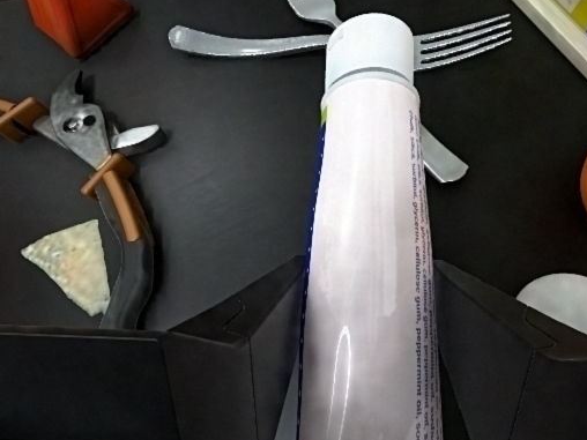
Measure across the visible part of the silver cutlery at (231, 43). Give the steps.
Actual size: about 8.7 cm
Endpoints: (168, 40), (321, 49)
Size in pixels = sqrt((321 - 168)^2 + (49 - 40)^2) = 153 px
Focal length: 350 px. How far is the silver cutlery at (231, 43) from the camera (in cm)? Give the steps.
Distance from the camera = focal length * actual size / size in pixels = 350 * 8.7 / 153 = 19.9 cm
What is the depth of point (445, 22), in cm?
20.9
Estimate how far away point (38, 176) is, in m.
0.18
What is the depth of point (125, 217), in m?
0.16
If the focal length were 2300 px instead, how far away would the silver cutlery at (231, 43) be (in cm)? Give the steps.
Distance from the camera = focal length * actual size / size in pixels = 2300 * 8.7 / 153 = 130.8 cm
